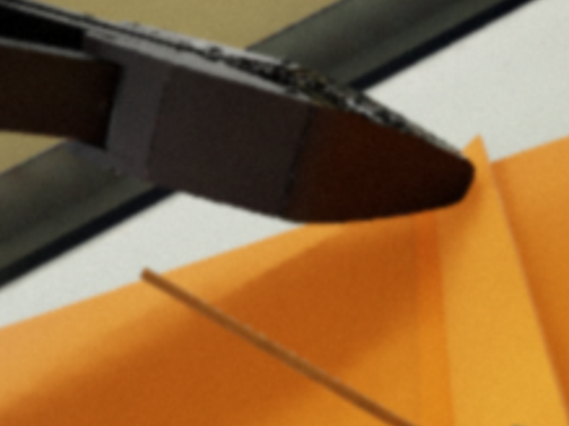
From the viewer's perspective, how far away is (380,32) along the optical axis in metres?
0.45

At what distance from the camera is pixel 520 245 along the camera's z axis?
15.0 centimetres

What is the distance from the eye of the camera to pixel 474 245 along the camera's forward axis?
147mm

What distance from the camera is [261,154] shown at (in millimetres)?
139

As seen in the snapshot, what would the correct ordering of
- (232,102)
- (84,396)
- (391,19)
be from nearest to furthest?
1. (232,102)
2. (84,396)
3. (391,19)

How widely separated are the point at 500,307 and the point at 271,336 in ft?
0.20

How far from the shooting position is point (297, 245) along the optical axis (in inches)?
8.05

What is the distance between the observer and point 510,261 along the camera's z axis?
129 mm

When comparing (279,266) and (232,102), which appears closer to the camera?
(232,102)

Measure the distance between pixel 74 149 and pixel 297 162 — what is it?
0.163 feet

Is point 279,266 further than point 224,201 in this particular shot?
Yes

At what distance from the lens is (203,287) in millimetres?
207

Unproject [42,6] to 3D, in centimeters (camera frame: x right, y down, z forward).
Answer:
(-5.9, -5.0, 15.9)

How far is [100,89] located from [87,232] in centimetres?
30.9

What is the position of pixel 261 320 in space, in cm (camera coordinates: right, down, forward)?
(-0.6, 2.8, 17.0)

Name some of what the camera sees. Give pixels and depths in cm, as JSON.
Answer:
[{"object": "grey cable grommet lid", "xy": [48, 250], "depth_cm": 42.7}]

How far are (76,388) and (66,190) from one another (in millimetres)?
231

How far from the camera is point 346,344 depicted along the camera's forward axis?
14.4cm
